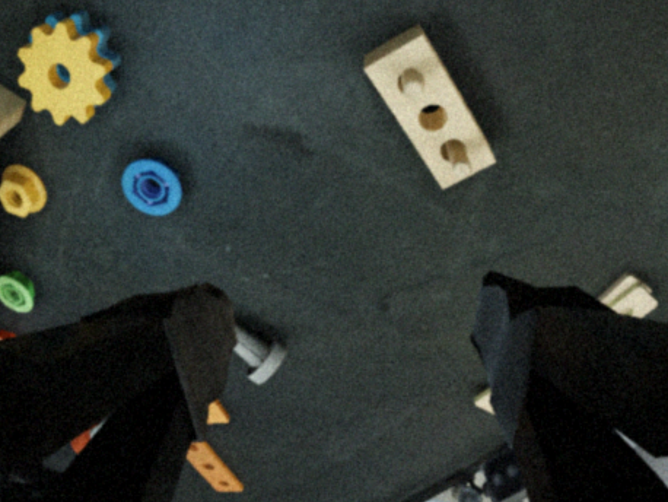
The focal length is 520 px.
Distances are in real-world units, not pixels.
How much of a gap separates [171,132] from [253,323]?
0.140 metres

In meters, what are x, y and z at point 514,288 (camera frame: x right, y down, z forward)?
(0.029, 0.006, 0.081)

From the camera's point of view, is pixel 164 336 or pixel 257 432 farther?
pixel 257 432

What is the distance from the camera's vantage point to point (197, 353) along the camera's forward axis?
84 mm

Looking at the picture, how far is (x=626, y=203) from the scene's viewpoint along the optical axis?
26.4 cm

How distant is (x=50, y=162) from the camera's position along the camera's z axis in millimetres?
271

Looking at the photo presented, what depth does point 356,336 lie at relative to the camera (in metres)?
0.341

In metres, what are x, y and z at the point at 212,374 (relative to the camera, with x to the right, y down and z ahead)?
(-0.022, 0.022, 0.089)

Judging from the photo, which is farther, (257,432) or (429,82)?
(257,432)

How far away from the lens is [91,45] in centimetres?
20.9

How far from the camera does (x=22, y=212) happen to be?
0.910ft

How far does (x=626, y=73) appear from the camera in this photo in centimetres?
21.7

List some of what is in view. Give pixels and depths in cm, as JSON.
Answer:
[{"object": "green round nut", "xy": [16, 295], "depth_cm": 33.2}, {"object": "yellow gear", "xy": [80, 104], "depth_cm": 22.7}, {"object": "light grey cylinder", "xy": [248, 346], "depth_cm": 32.5}, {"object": "light orange strip", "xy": [223, 482], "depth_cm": 49.2}]

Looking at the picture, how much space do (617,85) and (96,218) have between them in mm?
301

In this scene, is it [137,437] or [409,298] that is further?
[409,298]

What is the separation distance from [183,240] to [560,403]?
0.852 feet

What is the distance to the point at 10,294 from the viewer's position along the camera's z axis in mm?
329

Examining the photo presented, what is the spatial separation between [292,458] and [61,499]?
0.418 meters
